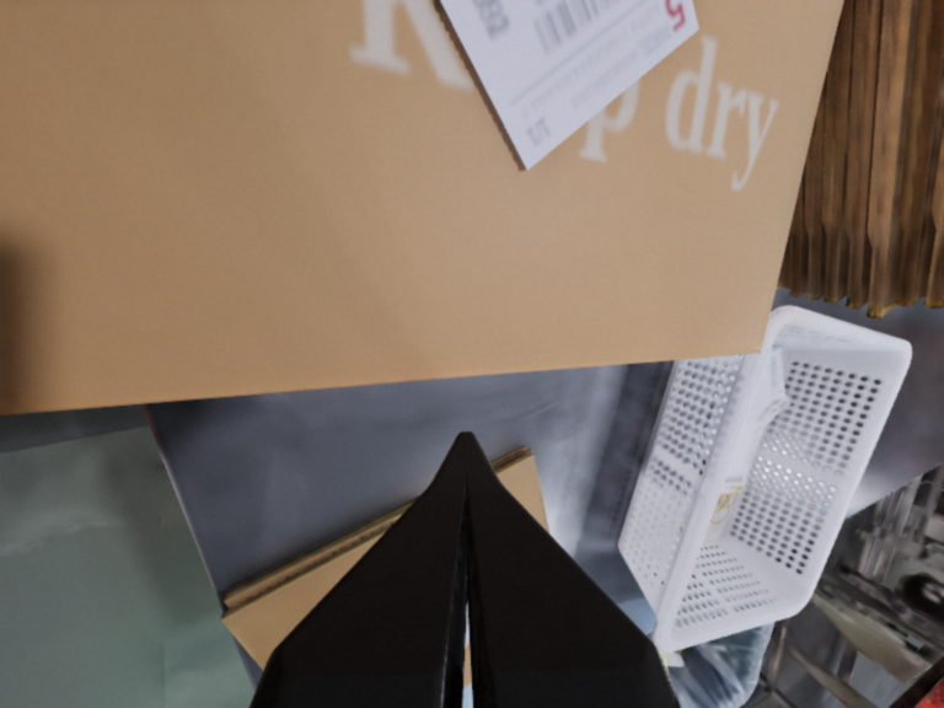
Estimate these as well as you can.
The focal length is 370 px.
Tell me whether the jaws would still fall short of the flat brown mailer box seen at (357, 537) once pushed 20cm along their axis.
no

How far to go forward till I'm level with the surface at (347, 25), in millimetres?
19mm

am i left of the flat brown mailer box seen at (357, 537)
no

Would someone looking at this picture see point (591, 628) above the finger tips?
no

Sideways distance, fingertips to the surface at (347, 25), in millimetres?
25mm to the left

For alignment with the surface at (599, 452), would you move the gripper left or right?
right

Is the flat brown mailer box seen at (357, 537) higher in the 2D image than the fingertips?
no

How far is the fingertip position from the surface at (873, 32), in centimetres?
28.3cm

